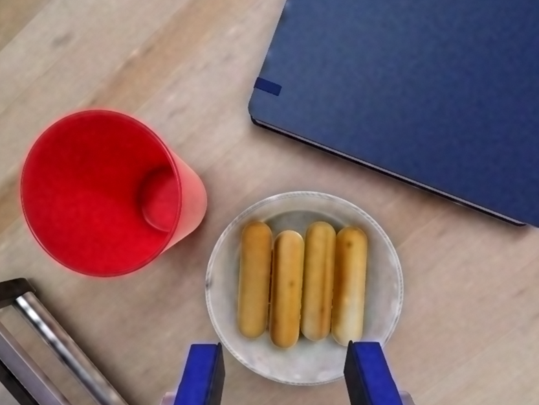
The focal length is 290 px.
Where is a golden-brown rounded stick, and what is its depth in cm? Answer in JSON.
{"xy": [310, 319], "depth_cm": 17.1}
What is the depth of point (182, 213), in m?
0.137
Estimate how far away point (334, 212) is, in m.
0.179
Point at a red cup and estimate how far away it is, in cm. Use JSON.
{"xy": [141, 197], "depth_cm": 21.2}
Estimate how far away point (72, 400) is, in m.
0.230
